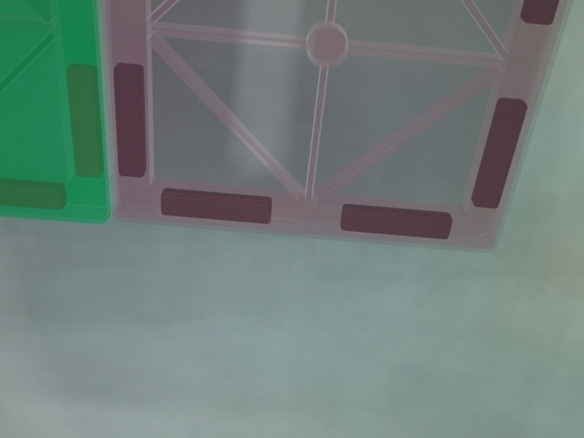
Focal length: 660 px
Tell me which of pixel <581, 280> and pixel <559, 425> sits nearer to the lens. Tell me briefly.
That's pixel <581, 280>.
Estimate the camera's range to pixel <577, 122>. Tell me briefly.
Pixel <577, 122> sits about 4.7 inches away.
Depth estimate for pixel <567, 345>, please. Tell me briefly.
Estimated at 5.9 inches.
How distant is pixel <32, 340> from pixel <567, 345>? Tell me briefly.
Roughly 4.8 inches.
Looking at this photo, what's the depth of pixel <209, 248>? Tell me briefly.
Maybe 5.4 inches.
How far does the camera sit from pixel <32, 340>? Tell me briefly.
5.9 inches or so.
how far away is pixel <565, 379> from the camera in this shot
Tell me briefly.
6.1 inches, roughly.
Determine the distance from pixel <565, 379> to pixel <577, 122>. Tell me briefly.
I get 2.6 inches.
